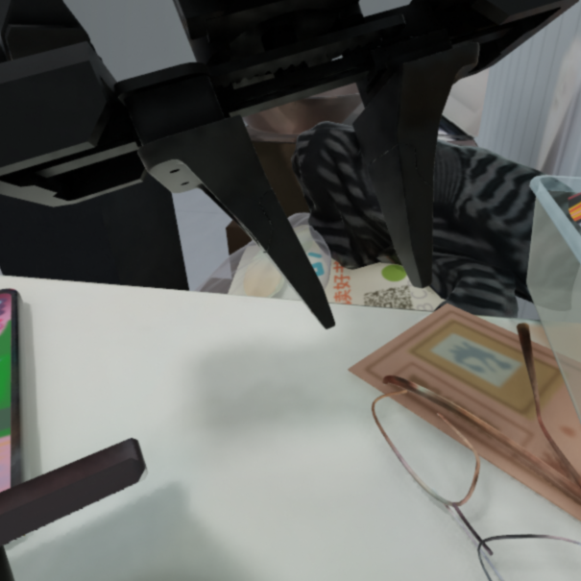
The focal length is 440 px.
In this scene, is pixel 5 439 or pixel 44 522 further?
pixel 5 439

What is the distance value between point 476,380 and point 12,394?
0.201 metres

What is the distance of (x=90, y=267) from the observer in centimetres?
49.7

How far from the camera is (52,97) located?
0.112 m

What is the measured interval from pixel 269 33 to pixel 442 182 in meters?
0.344

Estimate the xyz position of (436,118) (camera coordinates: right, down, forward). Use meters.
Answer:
(0.048, -0.057, 0.136)

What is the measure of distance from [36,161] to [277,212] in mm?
63

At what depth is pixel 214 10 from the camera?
0.112 m

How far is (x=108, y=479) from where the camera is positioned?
2.95 inches

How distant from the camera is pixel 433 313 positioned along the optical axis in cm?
24.5

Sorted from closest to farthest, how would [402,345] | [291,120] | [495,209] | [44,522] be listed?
[44,522] → [402,345] → [495,209] → [291,120]

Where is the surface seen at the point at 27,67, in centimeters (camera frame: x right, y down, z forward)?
(-6.4, -5.5, 11.4)

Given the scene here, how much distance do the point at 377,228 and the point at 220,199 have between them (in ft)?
1.197

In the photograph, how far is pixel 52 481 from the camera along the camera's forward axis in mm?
138

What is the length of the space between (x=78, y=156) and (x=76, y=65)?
1.27 inches

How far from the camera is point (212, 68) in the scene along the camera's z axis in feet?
0.415

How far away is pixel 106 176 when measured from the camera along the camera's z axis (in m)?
0.167

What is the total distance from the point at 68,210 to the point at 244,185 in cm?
39.3

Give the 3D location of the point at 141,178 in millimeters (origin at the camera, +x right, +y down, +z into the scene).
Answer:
(-55, -43, 170)

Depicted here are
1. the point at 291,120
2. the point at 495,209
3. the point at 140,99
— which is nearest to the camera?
the point at 140,99

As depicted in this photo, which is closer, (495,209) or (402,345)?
(402,345)

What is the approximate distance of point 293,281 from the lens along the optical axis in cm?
14.3

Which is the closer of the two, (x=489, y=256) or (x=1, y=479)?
(x=1, y=479)
